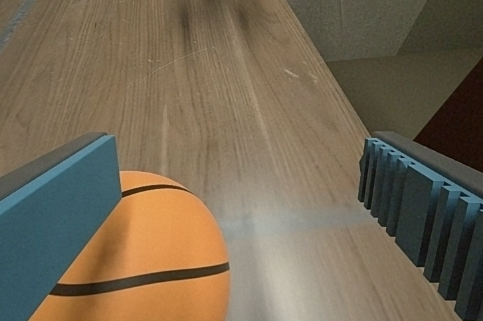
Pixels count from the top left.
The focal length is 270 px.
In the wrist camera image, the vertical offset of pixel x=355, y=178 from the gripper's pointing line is 8.1 cm down.
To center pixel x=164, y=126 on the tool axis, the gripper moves 7.8 cm left and 4.4 cm down.
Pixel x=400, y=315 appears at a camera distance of 19.0 cm.
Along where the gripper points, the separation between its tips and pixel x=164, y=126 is 21.6 cm.
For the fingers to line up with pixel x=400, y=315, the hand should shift 11.6 cm right.
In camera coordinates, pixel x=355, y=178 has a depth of 26.0 cm.
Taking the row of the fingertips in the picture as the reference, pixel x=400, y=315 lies below it.
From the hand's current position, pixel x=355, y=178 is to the right.
